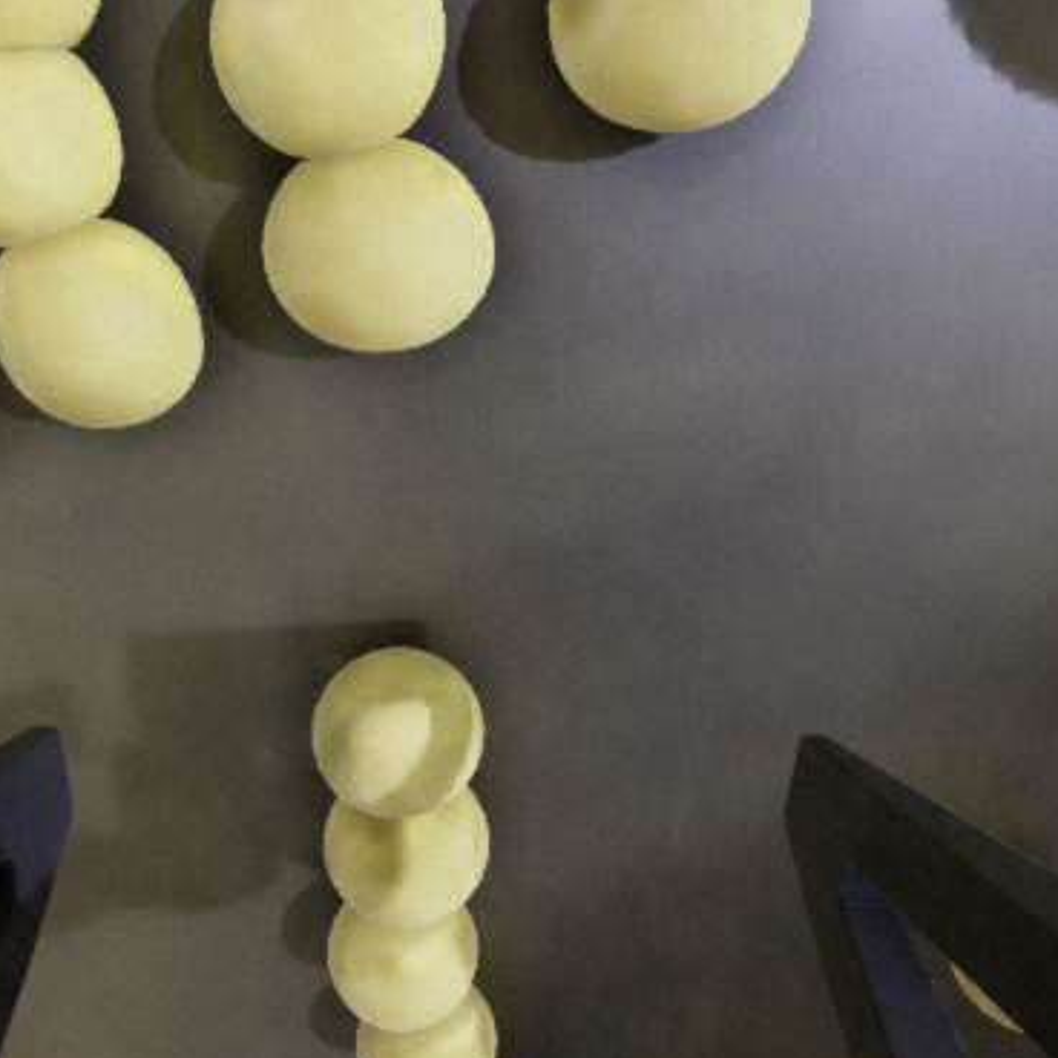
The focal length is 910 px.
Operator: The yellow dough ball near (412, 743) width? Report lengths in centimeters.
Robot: 3.1cm.
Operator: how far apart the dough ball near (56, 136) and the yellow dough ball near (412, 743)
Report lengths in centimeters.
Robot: 11.2cm.
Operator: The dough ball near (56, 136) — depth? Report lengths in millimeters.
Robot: 123mm.
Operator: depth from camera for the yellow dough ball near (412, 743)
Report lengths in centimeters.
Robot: 16.2cm.
